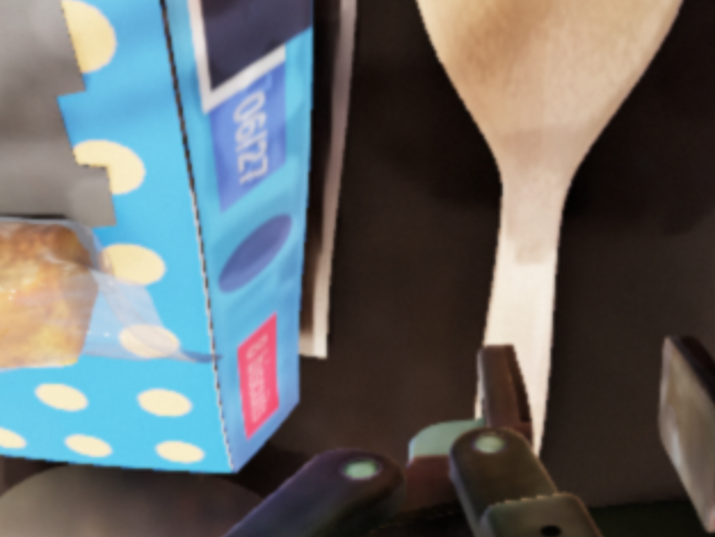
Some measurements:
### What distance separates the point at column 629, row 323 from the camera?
25.4 cm.

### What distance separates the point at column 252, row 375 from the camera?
21.2 cm.

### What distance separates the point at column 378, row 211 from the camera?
21.3 cm.

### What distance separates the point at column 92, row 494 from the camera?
29.5 cm.

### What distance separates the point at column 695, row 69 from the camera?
17.1 cm.

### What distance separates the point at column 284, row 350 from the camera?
21.9 cm.

